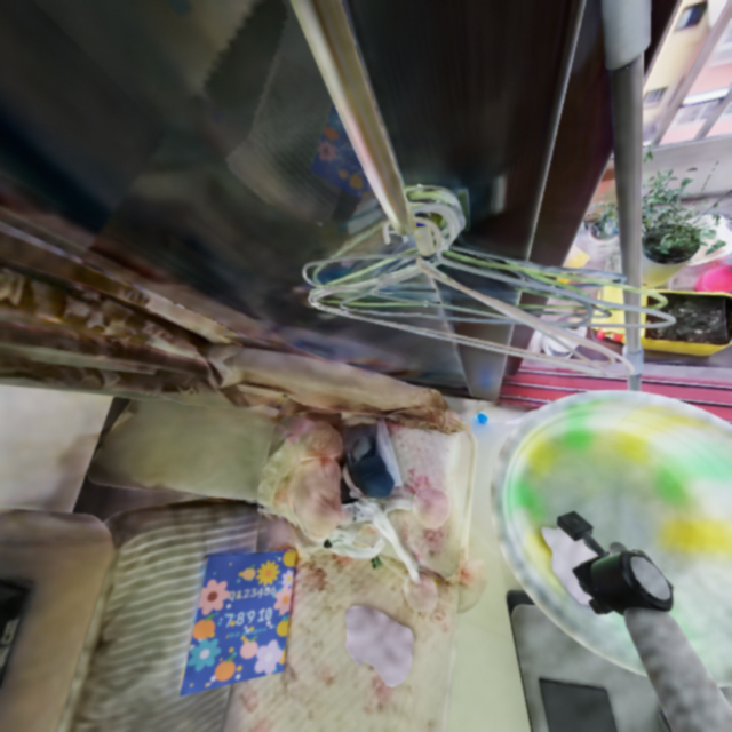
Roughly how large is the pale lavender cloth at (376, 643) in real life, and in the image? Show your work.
Physical span ≈ 16.9 cm
Edge pixels: (346, 626), (410, 663)
Apparent span = √((410 − 346)² + (663 − 626)²) = 74 px
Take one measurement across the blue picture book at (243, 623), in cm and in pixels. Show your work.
Physical span ≈ 24.2 cm
Edge pixels: (195, 618), (286, 628)
Apparent span = √((286 − 195)² + (628 − 618)²) = 92 px
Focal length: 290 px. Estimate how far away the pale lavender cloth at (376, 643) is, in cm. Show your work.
Distance = focal length × physical span ÷ apparent span = 290 × 16.9 ÷ 74 = 66.2 cm
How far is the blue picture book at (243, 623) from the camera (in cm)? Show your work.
Distance = focal length × physical span ÷ apparent span = 290 × 24.2 ÷ 92 = 76.3 cm
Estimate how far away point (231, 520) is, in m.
0.877
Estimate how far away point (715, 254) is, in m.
1.036
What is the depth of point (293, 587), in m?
0.853
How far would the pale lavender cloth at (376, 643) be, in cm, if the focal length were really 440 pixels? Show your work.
Distance = focal length × physical span ÷ apparent span = 440 × 16.9 ÷ 74 = 100.5 cm
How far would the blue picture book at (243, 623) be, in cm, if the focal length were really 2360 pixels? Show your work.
Distance = focal length × physical span ÷ apparent span = 2360 × 24.2 ÷ 92 = 620.8 cm
